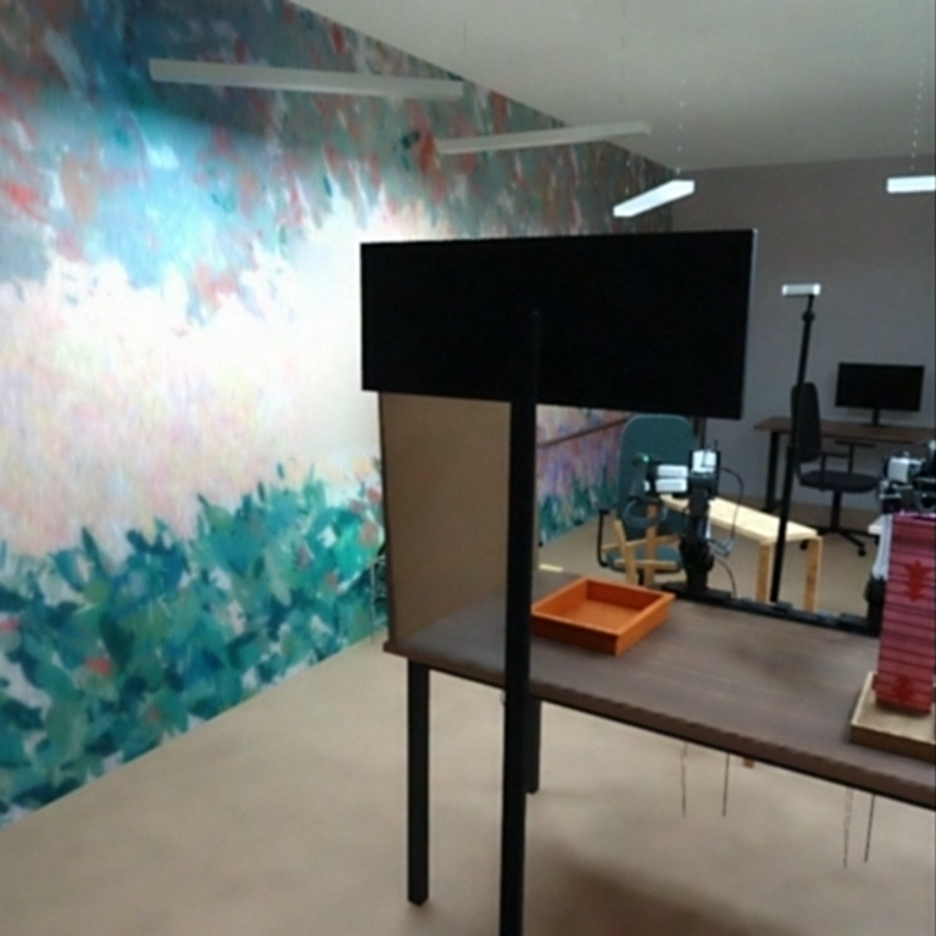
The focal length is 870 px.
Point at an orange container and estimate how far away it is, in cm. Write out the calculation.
Location: (607, 625)
Edges: (535, 603), (654, 627)
Apparent size = √((654 − 535)² + (627 − 603)²) = 121 px
True size ≈ 32.8 cm
Depth = focal length × true size / apparent size = 870 × 32.8 / 121 = 235.8 cm
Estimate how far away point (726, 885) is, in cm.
248.6
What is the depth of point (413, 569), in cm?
229.2
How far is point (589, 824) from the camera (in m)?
2.770
